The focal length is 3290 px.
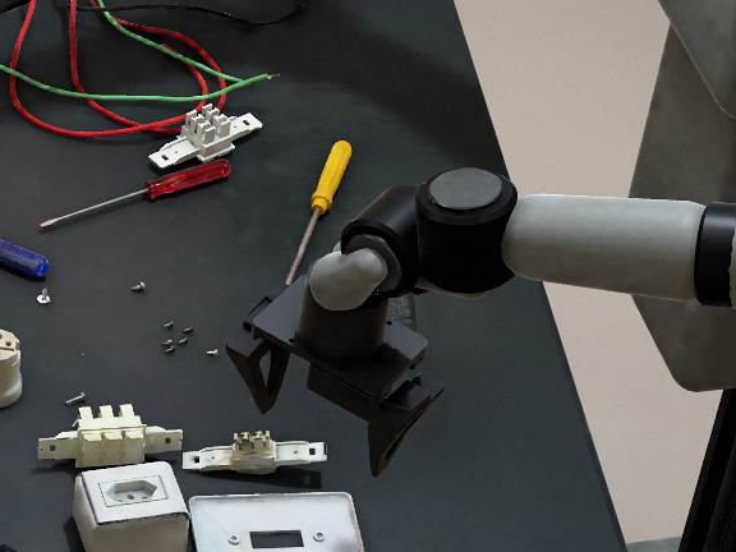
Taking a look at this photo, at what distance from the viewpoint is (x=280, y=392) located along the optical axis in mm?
2456

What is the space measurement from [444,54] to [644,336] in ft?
3.04

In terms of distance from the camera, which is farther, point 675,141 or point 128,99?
point 128,99

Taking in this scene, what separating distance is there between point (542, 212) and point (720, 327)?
0.50m

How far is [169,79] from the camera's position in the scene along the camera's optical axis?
2.72 meters

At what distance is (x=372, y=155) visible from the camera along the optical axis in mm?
2680

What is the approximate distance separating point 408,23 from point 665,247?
2.817 feet

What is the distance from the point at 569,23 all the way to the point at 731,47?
1769 mm

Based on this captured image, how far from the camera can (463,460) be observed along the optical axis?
2428 millimetres

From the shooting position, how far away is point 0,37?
2.73 metres

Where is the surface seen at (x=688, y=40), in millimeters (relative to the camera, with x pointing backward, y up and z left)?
(-2371, 170, -230)

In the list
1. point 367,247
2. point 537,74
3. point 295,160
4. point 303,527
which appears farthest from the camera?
point 537,74

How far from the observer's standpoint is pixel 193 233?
2578 mm

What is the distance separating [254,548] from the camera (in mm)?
2328

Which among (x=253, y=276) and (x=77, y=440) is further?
(x=253, y=276)

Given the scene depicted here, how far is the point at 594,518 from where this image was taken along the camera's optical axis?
7.878 feet

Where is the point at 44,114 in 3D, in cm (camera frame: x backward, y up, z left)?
(-266.3, 13.1, 26.2)
